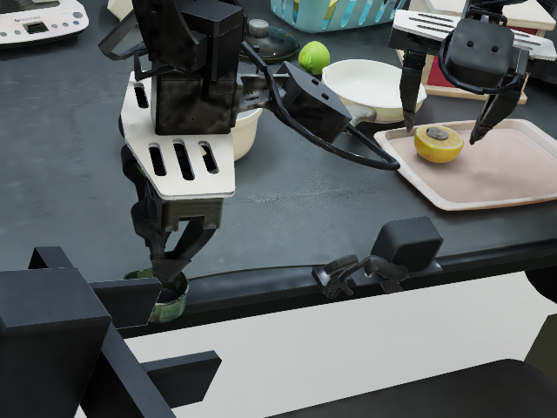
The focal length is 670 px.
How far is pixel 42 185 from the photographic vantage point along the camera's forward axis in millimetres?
597

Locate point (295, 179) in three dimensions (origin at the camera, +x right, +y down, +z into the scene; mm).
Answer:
(17, -29, 659)

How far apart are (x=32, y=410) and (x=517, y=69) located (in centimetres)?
45.3

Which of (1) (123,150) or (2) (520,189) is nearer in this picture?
(1) (123,150)

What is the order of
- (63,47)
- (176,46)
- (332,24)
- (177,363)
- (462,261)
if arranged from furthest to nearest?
(332,24)
(63,47)
(462,261)
(176,46)
(177,363)

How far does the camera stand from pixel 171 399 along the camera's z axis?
25.8 centimetres

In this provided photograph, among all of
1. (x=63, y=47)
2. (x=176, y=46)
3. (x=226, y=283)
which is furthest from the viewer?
(x=63, y=47)

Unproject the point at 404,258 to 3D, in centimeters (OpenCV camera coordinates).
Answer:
(10.1, 4.0, 54.1)

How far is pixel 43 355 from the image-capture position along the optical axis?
0.717 ft

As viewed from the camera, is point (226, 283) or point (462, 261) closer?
point (226, 283)

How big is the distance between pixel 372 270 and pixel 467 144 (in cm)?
28.9

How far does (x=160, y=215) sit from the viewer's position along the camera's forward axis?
14.60 inches

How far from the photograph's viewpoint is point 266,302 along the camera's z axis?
0.535 meters

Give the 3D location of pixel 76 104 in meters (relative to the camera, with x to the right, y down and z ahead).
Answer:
(-0.219, -0.114, 0.720)

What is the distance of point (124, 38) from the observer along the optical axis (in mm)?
870

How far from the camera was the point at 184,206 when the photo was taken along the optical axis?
0.368 m

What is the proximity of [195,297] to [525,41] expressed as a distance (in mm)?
388

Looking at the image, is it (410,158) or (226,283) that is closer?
(226,283)

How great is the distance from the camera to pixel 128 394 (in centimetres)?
22.6

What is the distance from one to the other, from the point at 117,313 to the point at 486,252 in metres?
0.411

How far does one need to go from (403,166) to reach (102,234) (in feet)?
1.009

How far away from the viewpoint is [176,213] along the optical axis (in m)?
0.370

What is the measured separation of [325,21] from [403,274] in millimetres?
574
